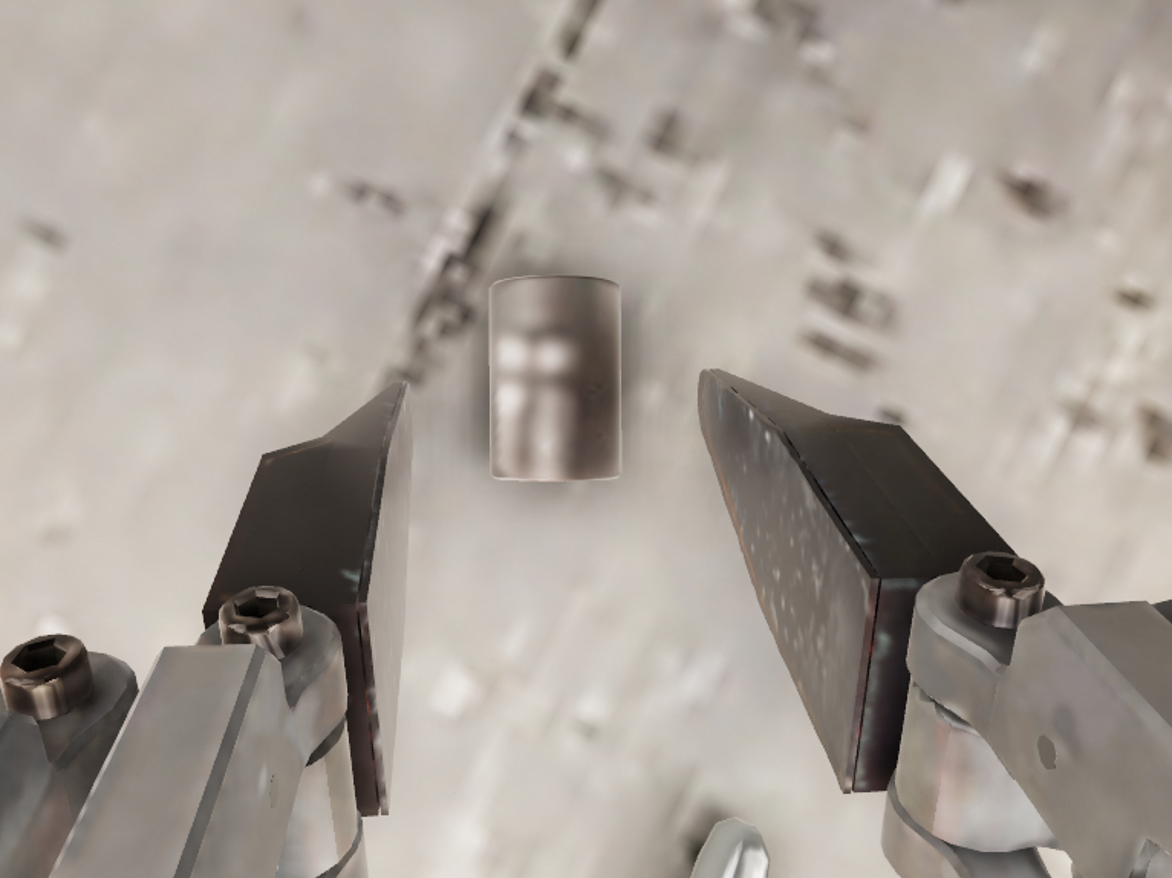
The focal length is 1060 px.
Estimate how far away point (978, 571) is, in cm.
7.0
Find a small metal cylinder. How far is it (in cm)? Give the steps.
Location: (530, 413)
Endpoints: (555, 275), (555, 480)
Size in pixels = 480 - 275 = 205 px
True size: about 2.5 cm
Depth = focal length * true size / size in pixels = 1060 * 2.5 / 205 = 12.9 cm
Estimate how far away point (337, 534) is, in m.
0.086
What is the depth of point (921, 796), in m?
0.074
